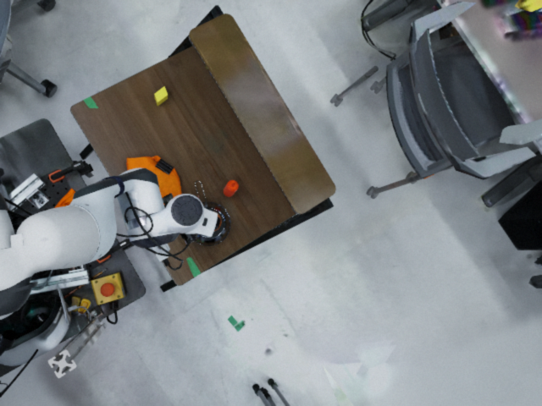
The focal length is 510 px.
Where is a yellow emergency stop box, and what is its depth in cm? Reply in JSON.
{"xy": [103, 284], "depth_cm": 139.0}
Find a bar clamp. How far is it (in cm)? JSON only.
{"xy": [82, 166], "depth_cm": 146.7}
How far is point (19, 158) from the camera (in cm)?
147.0
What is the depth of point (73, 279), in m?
1.430
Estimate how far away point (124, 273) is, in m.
1.498
